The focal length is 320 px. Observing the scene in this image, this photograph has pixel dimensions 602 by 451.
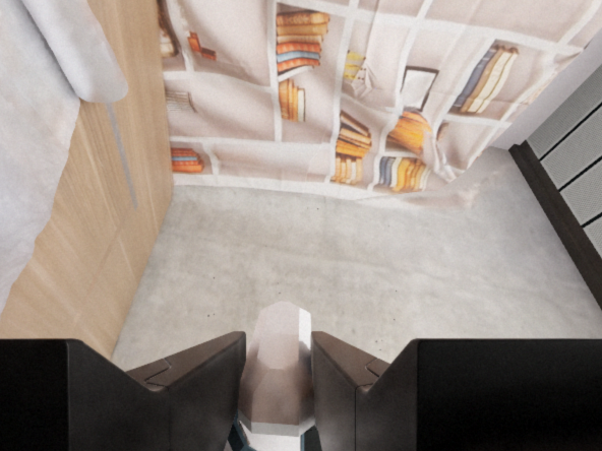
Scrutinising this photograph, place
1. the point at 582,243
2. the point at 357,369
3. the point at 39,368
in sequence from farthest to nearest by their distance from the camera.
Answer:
the point at 582,243 > the point at 357,369 > the point at 39,368

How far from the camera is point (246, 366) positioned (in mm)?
94

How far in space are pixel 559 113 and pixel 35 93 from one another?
1.946 metres

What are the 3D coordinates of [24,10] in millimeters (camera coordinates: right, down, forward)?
(-262, -204, 297)

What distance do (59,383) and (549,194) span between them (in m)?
1.880

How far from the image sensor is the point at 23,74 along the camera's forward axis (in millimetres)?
291

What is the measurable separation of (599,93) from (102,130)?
182.0 cm

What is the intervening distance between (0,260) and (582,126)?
6.285ft

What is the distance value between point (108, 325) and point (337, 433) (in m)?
0.755

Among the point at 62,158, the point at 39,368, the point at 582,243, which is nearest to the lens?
the point at 39,368

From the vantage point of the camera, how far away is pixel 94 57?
352 millimetres

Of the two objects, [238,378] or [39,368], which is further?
[238,378]

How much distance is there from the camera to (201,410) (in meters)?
0.064

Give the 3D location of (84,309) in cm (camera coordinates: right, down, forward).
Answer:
(-37.3, 14.5, 54.9)

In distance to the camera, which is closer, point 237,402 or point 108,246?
point 237,402

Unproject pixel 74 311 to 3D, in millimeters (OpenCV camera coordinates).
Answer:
(-366, 139, 514)

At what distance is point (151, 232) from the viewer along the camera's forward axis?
860 mm

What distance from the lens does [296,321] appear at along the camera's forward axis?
4.48 inches

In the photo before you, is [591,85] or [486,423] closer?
[486,423]

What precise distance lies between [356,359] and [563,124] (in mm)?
1919

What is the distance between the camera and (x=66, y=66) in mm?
358

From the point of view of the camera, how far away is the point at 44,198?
330 mm

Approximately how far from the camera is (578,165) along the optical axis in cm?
139.5
